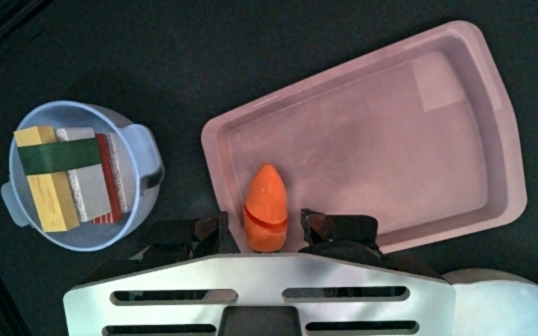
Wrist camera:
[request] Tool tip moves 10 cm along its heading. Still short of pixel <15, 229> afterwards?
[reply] no
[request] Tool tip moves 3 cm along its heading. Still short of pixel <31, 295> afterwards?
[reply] yes
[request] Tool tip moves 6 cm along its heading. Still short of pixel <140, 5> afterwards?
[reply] no
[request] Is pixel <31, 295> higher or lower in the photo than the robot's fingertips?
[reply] lower
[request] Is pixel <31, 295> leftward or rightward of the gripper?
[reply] left
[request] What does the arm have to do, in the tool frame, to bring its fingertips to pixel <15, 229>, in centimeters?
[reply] left: 29.2 cm, down: 3.9 cm and forward: 6.5 cm
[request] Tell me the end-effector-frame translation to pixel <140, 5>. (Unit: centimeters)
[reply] left: 11.1 cm, up: 18.5 cm and forward: 3.1 cm
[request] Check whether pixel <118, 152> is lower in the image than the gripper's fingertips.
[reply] no
